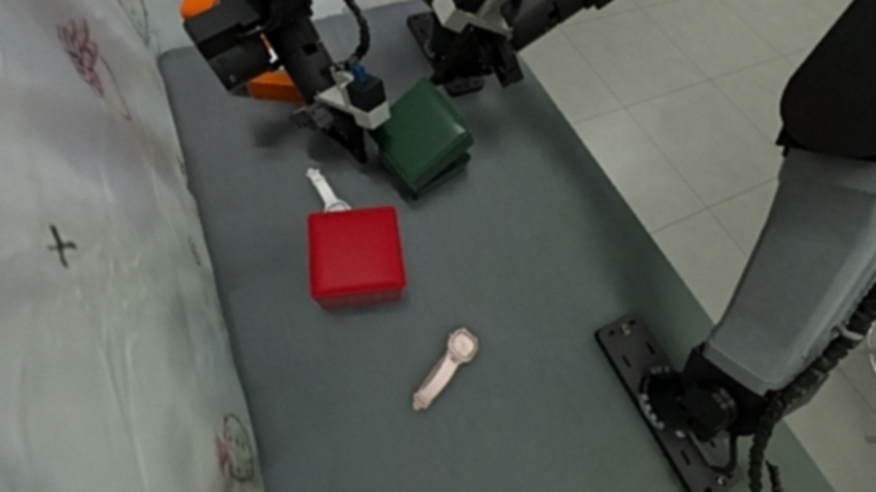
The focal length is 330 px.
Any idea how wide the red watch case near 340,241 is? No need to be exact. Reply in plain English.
The span of the red watch case near 340,241 from edge to edge is 4 inches.
